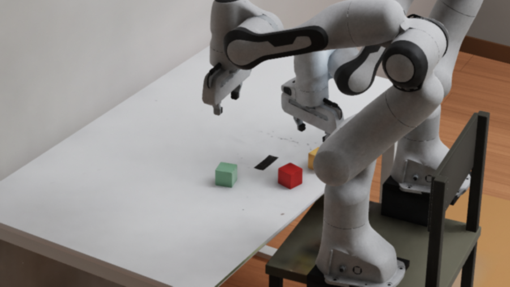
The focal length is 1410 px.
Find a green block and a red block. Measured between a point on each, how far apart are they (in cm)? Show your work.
Green block: pixel (223, 173), depth ~ 372.6 cm
Red block: pixel (285, 179), depth ~ 373.8 cm
Difference across the image ~ 16.3 cm
Depth difference = 373.8 - 372.6 = 1.2 cm
Straight-line distance = sqrt(difference across the image**2 + depth difference**2) = sqrt(16.3**2 + 1.2**2) = 16.3 cm
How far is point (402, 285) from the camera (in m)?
3.661
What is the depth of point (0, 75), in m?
3.633
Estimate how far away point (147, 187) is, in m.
3.736
